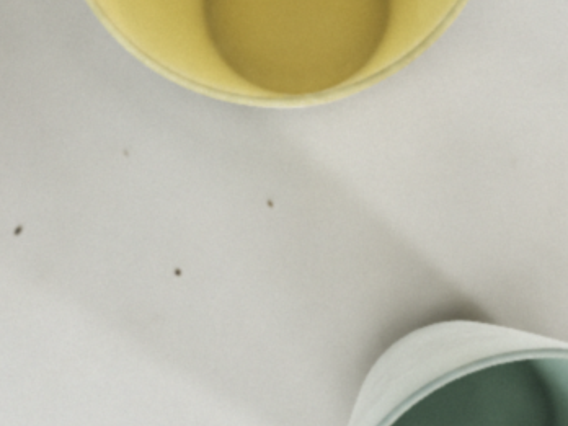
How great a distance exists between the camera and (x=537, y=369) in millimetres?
197

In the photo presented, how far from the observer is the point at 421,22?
15.1cm

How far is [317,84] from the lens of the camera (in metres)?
0.201

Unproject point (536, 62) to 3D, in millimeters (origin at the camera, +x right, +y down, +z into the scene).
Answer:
(70, -42, 200)

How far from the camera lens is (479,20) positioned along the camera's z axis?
0.658 feet

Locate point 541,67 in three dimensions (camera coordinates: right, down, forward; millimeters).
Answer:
(72, -40, 200)

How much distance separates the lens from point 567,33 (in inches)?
7.85

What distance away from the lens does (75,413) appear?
0.210 meters

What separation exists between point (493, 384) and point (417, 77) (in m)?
0.086

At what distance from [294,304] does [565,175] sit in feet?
0.272

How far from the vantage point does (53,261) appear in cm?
20.9

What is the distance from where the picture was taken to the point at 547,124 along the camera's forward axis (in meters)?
0.200

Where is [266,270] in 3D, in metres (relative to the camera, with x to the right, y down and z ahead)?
(-0.004, 0.015, 0.206)

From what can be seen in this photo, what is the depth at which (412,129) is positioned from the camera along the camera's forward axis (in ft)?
0.664

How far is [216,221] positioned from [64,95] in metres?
0.054

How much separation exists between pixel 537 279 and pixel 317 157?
2.74 inches
